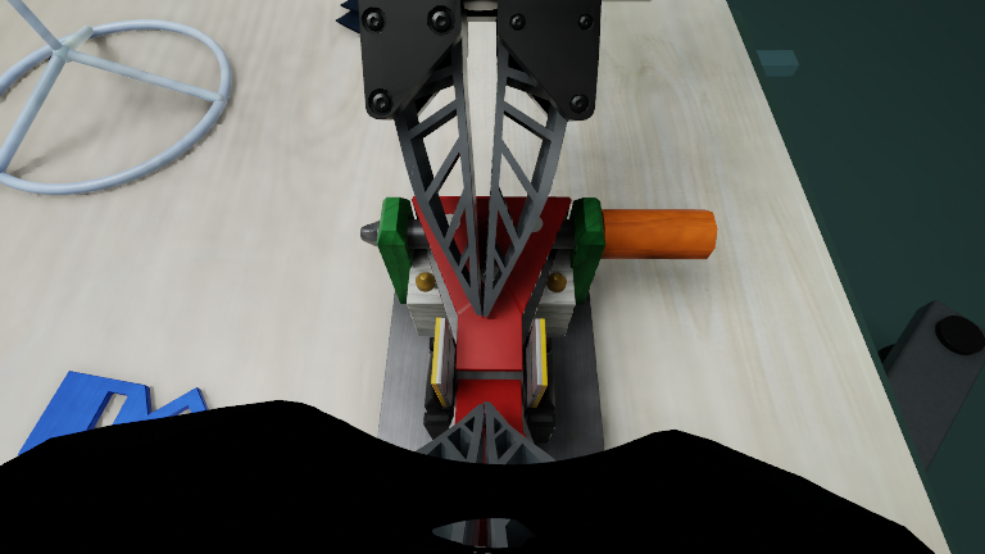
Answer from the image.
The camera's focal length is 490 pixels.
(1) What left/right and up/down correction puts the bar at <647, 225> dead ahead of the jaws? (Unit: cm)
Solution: right: 5.5, up: 5.1
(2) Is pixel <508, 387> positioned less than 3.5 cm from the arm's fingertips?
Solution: yes
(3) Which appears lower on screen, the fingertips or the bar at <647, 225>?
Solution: the fingertips
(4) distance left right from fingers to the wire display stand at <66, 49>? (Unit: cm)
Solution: left: 21.1
